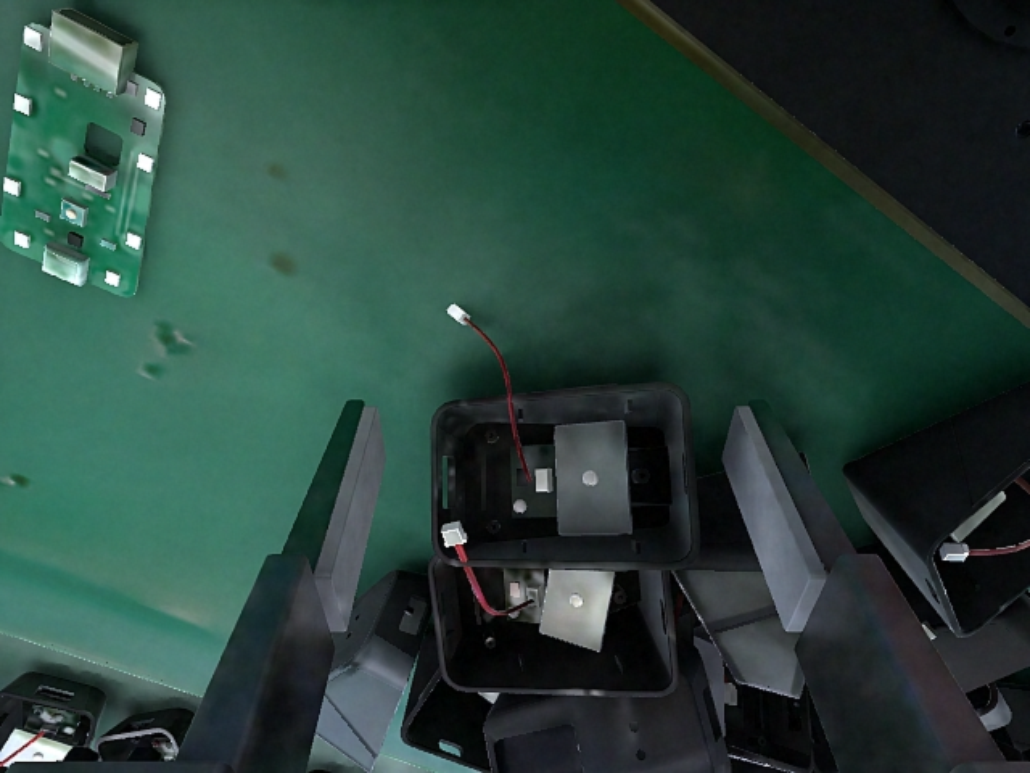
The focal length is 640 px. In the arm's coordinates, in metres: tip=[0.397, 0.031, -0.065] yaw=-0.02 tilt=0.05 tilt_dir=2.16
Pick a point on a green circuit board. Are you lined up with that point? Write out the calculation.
Green circuit board: pixel (50, 169)
Spot straight below the gripper: (554, 409)
Error right in the image: about -0.113 m
Error up in the image: about 0.057 m
Image right, in the arm's axes = (cos(yaw), sin(yaw)) = (cos(-0.02), sin(-0.02)) = (1.000, -0.020)
Image up, in the arm's axes = (-sin(yaw), cos(yaw)) = (0.020, 1.000)
Move = error right * image right + error up * image up = -0.113 * (1.000, -0.020) + 0.057 * (0.020, 1.000) = (-0.112, 0.059) m
Target = tip + move = (0.397, 0.031) + (-0.112, 0.059) = (0.285, 0.090) m
Distance to move = sqrt((-0.112)^2 + 0.059^2) = 0.127 m
Lined up (within 0.02 m)? 0.127 >= 0.02, so no
